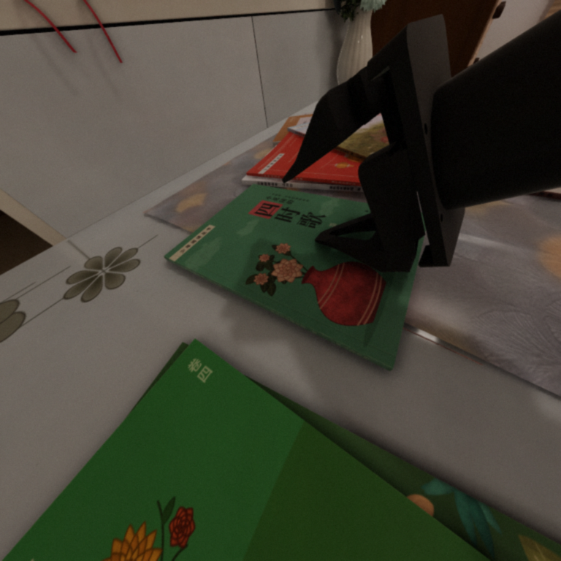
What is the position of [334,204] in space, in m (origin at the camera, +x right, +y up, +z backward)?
(0.064, 0.092, -0.220)

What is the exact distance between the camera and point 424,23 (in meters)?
0.068

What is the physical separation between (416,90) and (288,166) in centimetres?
25.2

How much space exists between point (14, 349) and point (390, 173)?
318 mm

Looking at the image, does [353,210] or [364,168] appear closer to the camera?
[364,168]

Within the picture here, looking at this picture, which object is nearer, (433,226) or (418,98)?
(418,98)

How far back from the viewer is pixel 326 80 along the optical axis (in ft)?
2.040

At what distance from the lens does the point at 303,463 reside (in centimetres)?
8.8

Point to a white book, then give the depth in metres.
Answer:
(293,182), 0.266 metres

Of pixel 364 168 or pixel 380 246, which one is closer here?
pixel 364 168

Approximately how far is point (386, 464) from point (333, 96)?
17.4 centimetres

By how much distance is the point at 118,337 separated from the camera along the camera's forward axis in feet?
0.516

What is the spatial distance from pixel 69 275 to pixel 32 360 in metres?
0.104

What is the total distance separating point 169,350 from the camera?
0.472ft

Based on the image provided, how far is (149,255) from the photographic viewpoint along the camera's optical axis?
0.221m

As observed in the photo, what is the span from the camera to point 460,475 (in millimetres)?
88

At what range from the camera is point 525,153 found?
0.063 m

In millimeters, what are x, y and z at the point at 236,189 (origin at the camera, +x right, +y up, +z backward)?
(-70, 145, -292)
